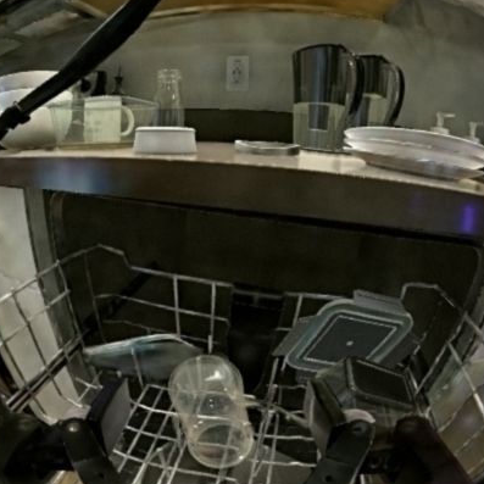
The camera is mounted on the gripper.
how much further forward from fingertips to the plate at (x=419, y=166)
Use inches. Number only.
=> 3.9
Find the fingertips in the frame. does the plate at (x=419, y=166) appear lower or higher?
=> higher
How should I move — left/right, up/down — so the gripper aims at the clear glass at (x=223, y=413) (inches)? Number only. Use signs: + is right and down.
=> [0.2, 2.6]
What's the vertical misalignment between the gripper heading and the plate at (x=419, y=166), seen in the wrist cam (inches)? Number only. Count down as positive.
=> -5.4
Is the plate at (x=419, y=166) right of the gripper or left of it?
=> right
